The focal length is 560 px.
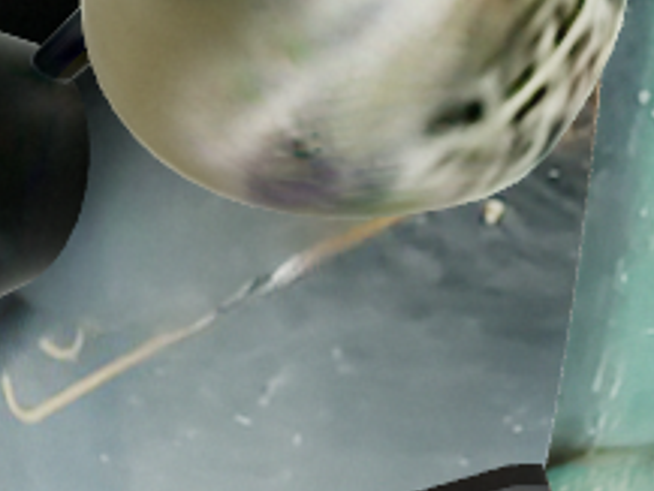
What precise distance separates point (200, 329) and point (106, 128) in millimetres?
56

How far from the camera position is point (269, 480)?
0.14 meters

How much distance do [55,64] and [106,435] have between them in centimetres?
9.8

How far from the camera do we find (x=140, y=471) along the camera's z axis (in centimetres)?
14.6

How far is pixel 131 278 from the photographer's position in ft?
0.45

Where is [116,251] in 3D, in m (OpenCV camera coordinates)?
(-0.054, 0.000, 0.136)

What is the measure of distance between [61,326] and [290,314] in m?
0.07

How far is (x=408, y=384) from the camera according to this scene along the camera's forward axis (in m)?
0.13

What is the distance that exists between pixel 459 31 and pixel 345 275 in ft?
0.31

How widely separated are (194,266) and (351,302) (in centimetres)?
3.9

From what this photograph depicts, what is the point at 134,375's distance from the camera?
0.14 meters

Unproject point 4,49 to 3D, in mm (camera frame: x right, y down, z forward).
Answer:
(-72, -46, 106)

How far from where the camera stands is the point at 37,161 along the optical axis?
11.1 centimetres

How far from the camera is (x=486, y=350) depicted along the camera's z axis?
0.13 m

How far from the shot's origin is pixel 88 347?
142mm

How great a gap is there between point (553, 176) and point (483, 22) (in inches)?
3.62

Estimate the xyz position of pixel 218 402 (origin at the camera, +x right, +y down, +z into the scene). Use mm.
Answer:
(-29, 39, 138)

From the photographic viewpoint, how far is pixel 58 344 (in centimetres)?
14.3
